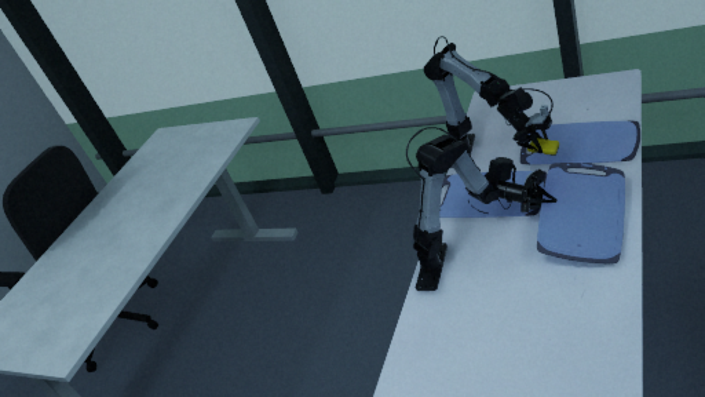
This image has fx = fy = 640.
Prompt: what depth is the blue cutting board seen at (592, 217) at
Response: ~6.3 feet

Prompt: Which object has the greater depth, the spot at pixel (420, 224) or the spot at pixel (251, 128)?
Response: The spot at pixel (251, 128)

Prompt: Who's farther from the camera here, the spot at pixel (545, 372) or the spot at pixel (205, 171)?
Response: The spot at pixel (205, 171)

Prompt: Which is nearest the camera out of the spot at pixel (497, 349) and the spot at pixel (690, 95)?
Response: The spot at pixel (497, 349)

